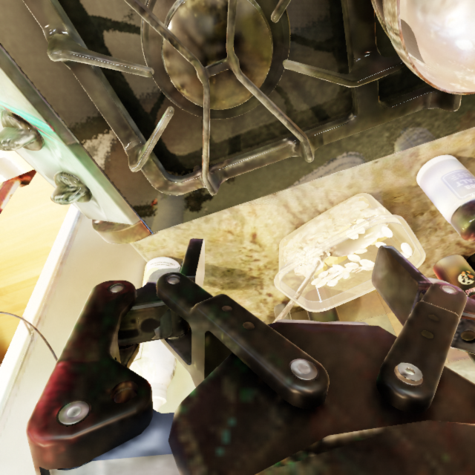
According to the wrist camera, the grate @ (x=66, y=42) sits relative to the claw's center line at 11 centimeters up.
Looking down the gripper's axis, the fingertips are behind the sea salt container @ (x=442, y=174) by 20 centimeters.
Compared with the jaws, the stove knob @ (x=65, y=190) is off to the left.
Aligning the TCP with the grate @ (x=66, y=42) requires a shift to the left.
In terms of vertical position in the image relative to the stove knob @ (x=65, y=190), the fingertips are further down.
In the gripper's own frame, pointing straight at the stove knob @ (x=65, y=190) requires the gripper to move down.
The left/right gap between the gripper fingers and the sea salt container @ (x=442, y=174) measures 21 centimeters to the right.
